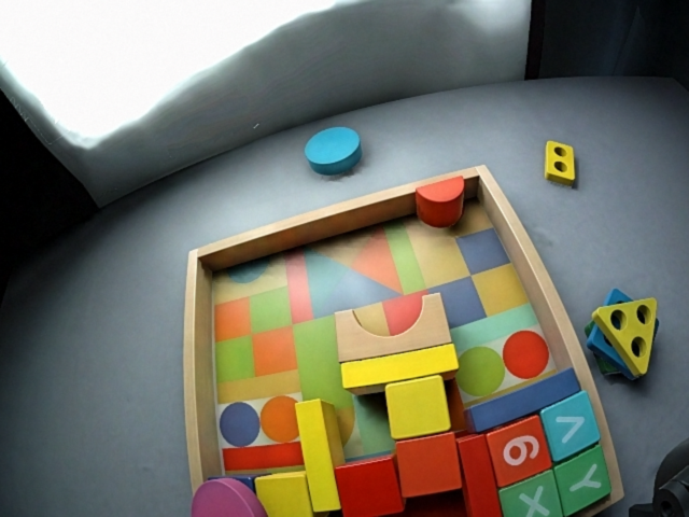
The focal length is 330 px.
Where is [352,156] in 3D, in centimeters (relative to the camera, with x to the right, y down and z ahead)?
(0.7, -8.7, 27.3)

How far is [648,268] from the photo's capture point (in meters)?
0.173

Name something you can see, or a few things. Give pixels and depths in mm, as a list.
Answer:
- wooden arch block [369, 344]: 165 mm
- green cube [591, 475]: 102 mm
- long blue block [517, 399]: 133 mm
- teal cube [568, 423]: 119 mm
- orange-red cube [423, 466]: 128 mm
- long yellow block [313, 414]: 152 mm

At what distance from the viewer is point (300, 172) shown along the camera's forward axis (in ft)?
0.966

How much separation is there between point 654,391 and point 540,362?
9.5cm

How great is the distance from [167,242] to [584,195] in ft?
1.253

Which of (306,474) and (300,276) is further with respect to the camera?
(300,276)

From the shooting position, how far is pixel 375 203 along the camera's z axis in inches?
8.66

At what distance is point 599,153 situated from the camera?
0.234 meters

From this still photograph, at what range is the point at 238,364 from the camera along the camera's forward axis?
206 millimetres

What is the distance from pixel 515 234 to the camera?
18.5cm

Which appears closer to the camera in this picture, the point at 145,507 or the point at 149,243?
the point at 145,507

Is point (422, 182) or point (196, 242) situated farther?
point (196, 242)

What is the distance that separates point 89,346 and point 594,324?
0.423 meters

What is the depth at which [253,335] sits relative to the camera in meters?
0.214

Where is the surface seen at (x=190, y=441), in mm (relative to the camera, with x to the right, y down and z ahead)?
(-93, 110, 161)

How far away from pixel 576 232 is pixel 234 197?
299mm

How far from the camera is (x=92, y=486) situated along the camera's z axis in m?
0.176
